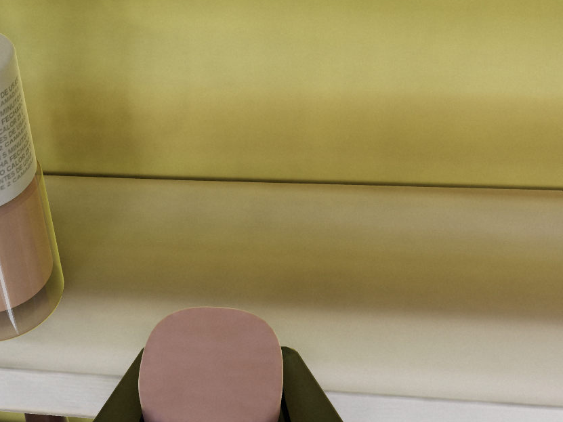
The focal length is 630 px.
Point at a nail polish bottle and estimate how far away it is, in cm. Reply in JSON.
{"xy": [213, 411], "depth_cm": 7.1}
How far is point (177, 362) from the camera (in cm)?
7.6
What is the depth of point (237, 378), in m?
0.07
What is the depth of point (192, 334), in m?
0.08
